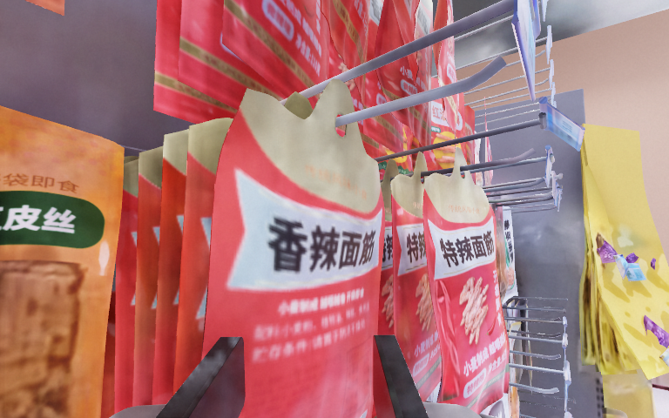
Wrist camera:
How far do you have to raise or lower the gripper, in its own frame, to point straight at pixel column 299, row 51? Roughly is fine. up: 0.18 meters
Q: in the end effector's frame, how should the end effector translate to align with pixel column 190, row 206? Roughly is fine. left: 0.06 meters, up: 0.05 meters
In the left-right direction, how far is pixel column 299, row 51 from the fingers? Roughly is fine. left: 0.02 meters
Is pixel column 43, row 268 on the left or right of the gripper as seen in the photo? left
